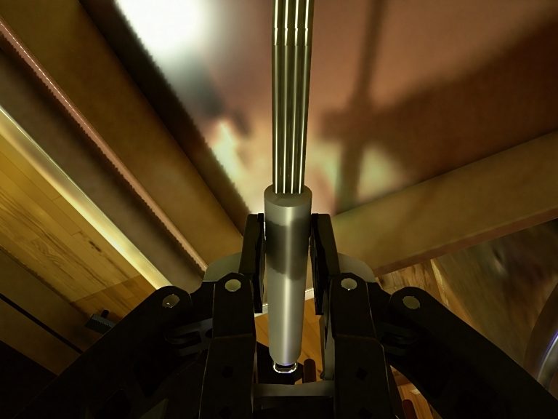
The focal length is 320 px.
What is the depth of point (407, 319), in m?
0.091
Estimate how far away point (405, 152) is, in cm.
30.8
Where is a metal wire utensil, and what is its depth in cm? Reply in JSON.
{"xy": [288, 33], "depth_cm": 9.2}
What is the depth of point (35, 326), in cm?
127.8
